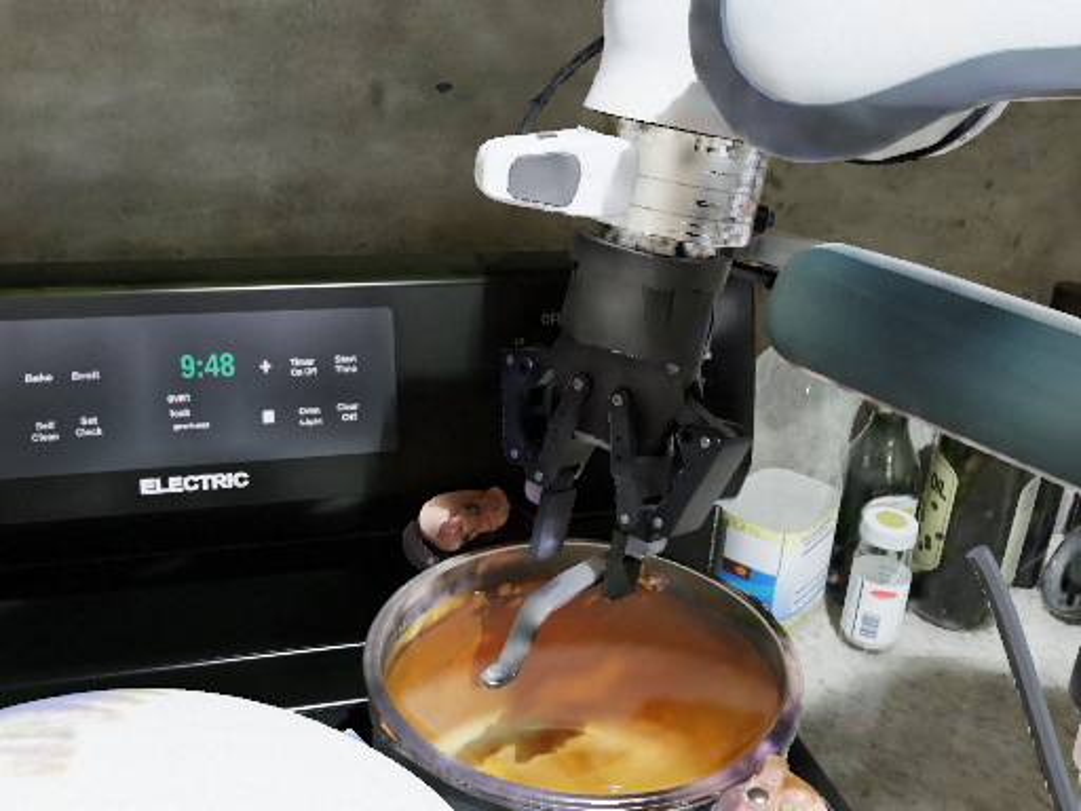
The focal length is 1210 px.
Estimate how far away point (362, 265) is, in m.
0.754
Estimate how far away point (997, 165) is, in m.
0.965
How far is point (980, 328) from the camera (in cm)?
23.1
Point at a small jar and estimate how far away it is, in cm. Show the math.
Location: (870, 581)
Edges: (847, 593), (905, 605)
Size in pixels = √((905 − 847)² + (605 − 593)²) = 59 px
True size ≈ 4.5 cm
Depth = focal length × true size / size in pixels = 1210 × 4.5 / 59 = 92.3 cm
